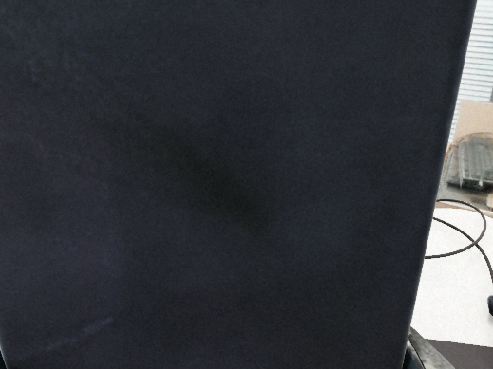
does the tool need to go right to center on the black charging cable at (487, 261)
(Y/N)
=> Y.
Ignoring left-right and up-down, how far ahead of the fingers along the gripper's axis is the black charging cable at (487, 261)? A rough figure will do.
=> In the gripper's forward direction, the gap from the tips to the black charging cable at (487, 261) measures 24 centimeters.
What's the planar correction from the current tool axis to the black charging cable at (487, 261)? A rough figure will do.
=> To center the black charging cable at (487, 261) on the tool axis, the gripper moves 21 centimeters right and 17 centimeters down.
